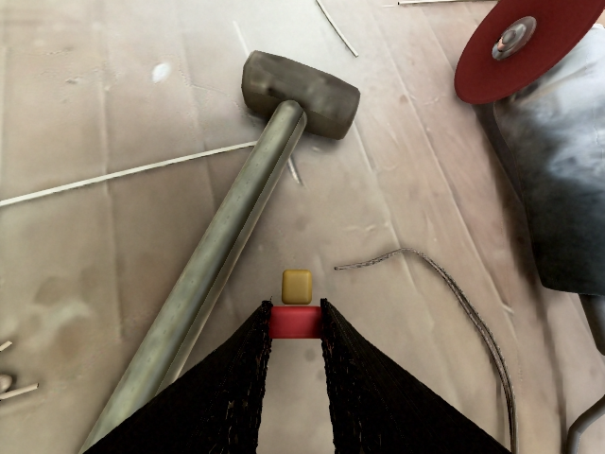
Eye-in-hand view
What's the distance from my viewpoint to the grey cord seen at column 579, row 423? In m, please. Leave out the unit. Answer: 0.141
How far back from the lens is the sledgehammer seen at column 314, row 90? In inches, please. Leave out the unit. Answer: 5.7
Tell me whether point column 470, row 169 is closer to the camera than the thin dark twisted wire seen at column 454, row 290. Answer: No
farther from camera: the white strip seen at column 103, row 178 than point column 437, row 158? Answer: No
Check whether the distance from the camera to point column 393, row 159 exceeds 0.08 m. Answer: Yes
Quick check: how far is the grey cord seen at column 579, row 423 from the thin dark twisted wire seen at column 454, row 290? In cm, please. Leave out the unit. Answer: 12.8
